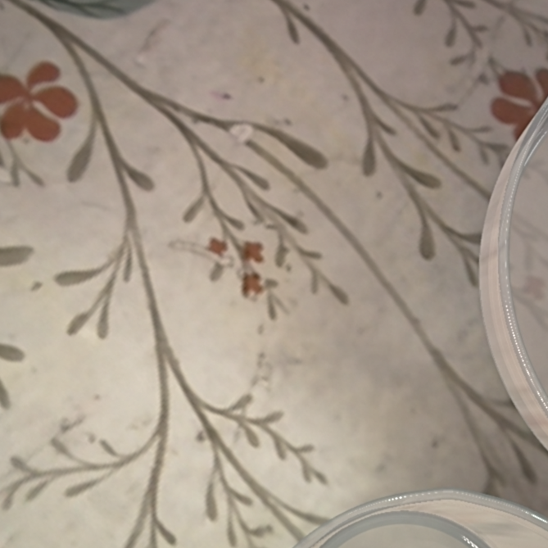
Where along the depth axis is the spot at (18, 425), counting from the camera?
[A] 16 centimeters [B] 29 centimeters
A

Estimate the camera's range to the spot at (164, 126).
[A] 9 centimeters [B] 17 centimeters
B

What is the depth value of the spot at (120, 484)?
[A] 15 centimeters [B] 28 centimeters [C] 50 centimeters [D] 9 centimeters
A

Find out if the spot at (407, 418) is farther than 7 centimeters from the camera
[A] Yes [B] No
A

